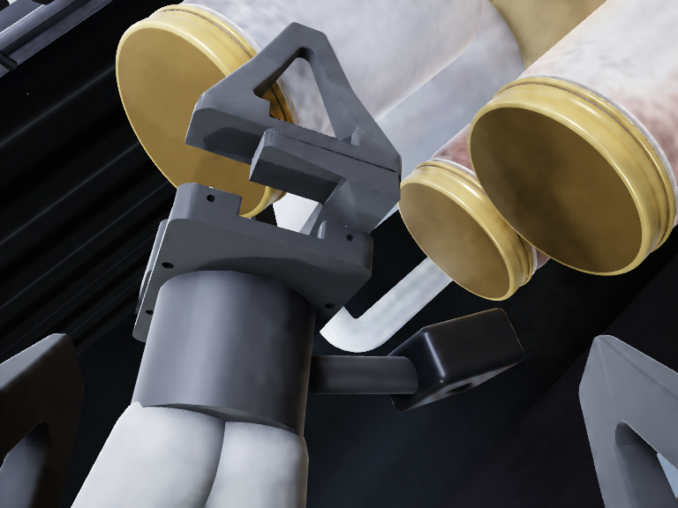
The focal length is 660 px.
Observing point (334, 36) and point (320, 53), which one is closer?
point (320, 53)

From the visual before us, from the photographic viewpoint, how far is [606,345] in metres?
0.109

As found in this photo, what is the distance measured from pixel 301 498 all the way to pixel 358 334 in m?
0.280

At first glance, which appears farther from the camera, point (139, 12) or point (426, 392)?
point (139, 12)

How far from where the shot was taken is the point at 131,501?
0.191 metres

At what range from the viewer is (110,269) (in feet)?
4.324

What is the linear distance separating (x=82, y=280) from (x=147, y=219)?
0.163 metres

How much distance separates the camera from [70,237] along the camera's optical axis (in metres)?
1.019

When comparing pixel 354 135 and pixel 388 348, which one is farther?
pixel 388 348

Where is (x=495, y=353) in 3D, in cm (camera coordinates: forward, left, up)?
(24.8, -5.9, -3.7)

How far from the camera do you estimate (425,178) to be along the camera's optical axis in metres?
0.350

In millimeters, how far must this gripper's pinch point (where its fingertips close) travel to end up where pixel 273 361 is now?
94

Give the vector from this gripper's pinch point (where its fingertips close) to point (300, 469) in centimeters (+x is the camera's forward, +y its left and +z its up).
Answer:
(9.1, 1.1, -4.9)

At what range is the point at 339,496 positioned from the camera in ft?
5.644

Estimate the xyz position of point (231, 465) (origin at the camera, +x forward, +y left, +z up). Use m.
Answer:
(0.197, 0.032, -0.063)

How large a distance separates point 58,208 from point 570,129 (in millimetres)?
843

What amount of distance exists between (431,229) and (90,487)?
0.238 metres

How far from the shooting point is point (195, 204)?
0.195 meters

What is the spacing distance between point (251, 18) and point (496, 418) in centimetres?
173.3

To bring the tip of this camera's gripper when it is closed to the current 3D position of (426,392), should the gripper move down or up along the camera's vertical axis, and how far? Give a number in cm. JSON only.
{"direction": "down", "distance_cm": 3.2}

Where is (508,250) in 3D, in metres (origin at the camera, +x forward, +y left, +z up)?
(0.336, -0.086, 0.002)

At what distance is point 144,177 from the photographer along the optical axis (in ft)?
3.427

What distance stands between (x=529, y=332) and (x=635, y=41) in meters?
1.736

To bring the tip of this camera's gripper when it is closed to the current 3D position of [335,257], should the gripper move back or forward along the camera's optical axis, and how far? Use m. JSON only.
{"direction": "forward", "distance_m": 0.088}

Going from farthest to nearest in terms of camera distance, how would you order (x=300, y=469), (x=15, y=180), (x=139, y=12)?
(x=15, y=180)
(x=139, y=12)
(x=300, y=469)

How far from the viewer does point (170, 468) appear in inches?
7.50

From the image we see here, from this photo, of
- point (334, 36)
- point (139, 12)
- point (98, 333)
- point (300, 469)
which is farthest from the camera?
point (98, 333)
